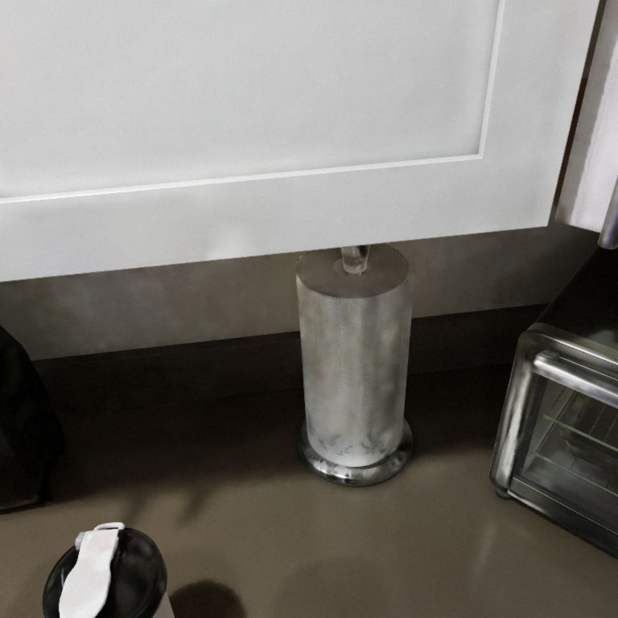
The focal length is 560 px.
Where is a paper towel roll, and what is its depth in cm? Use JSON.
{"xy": [356, 345], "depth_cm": 61.2}
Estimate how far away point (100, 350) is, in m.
0.83
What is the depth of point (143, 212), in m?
0.36
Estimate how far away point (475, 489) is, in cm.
73.3
